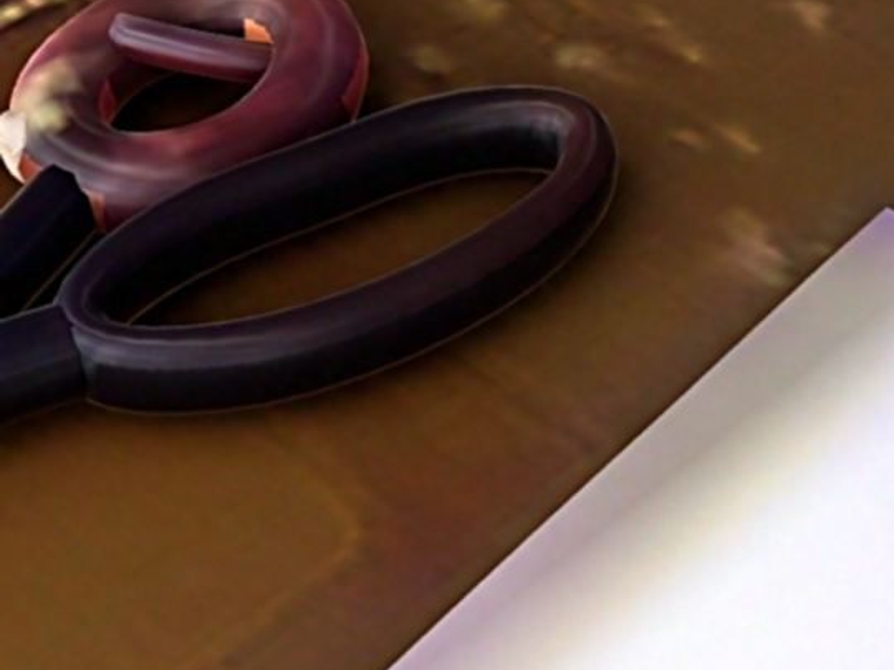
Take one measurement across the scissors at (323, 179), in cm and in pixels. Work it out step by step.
True size ~ 9.3 cm
Endpoints: (11, 199), (617, 161)
Apparent size = sqrt((617 - 11)**2 + (199 - 161)**2) = 607 px
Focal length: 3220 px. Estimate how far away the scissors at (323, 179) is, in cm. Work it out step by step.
Depth = focal length * true size / apparent size = 3220 * 9.3 / 607 = 49.3 cm
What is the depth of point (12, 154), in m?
0.503
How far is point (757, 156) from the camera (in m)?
0.522
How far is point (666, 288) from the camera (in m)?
0.499
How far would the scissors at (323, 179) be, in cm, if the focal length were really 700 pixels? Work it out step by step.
Depth = focal length * true size / apparent size = 700 * 9.3 / 607 = 10.7 cm
